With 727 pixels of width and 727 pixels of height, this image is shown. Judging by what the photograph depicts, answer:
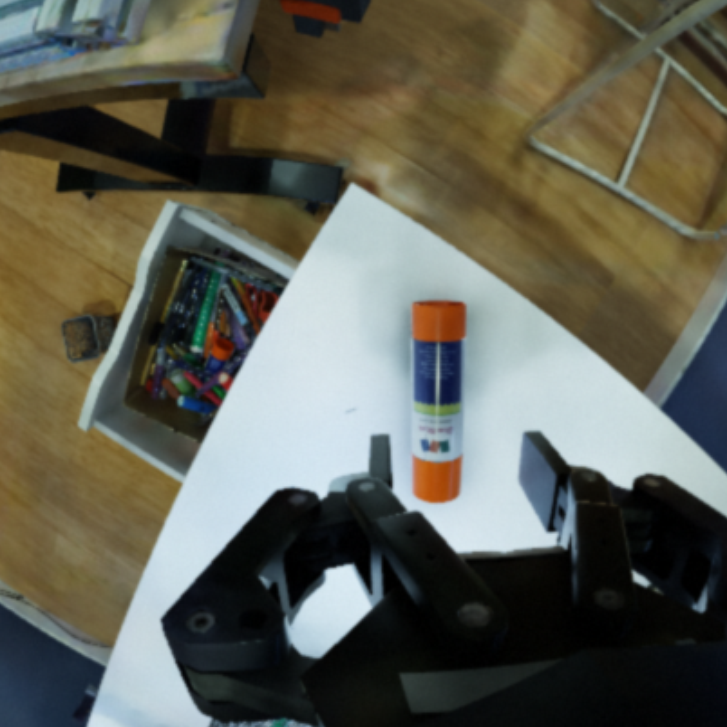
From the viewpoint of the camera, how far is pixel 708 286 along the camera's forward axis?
3.027 feet

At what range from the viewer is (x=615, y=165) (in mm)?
873

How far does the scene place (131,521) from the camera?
1121 mm

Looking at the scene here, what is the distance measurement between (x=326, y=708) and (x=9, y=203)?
136.3cm

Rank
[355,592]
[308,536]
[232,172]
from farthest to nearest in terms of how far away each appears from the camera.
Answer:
[232,172] > [355,592] > [308,536]

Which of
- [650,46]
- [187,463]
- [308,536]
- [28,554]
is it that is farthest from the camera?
[28,554]

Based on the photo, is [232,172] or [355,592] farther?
[232,172]

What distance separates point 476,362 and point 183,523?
20.9cm

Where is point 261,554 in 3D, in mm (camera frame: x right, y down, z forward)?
(-22, 41, 92)

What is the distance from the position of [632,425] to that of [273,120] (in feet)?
3.008

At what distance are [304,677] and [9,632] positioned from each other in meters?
1.815

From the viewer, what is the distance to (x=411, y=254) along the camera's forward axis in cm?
23.1

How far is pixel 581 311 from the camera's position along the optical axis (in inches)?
37.61

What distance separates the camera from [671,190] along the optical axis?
2.875ft

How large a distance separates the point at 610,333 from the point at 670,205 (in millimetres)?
357

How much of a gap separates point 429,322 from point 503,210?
80.9 cm

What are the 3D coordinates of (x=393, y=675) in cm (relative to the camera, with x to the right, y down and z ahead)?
(0.4, 5.0, 6.2)

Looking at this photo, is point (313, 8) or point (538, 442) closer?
point (538, 442)

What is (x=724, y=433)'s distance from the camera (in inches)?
27.32

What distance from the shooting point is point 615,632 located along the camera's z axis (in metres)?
0.061

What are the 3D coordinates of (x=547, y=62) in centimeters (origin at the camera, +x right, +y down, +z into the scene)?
(39.9, -68.4, 82.6)

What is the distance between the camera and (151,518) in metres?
1.114
